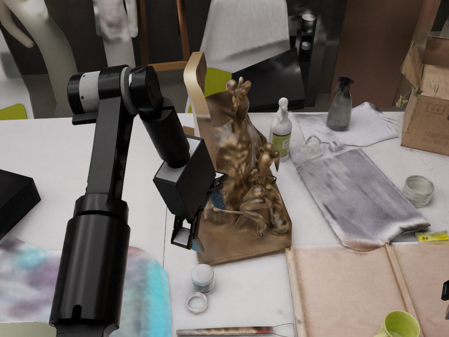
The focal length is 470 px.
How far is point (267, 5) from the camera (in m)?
2.338
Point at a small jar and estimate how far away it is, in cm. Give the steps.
Location: (199, 283)
Edges: (191, 279), (213, 279)
Size in pixels = 213 - 191 = 22 px
Physical size ≈ 5.5 cm
Distance = focal length × physical size / size in pixels = 470 × 5.5 / 22 = 117.5 cm
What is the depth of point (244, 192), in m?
1.338
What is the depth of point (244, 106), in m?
1.309
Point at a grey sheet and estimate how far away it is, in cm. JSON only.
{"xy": [376, 210], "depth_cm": 139.3}
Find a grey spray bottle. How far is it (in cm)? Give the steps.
Location: (341, 105)
Edges: (336, 131), (344, 92)
Size in pixels = √((344 - 336)² + (131 - 92)²) = 40 px
Physical size ≈ 14.4 cm
Distance = focal length × physical size / size in pixels = 470 × 14.4 / 40 = 169.2 cm
